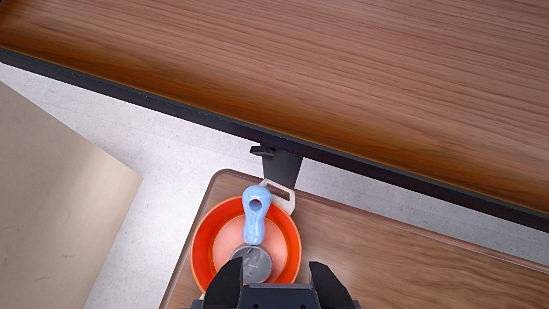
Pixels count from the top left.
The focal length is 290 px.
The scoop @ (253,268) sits 25 centimetres from the camera.
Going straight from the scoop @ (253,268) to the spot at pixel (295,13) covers 21 centimetres.
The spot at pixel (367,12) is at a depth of 23 centimetres.
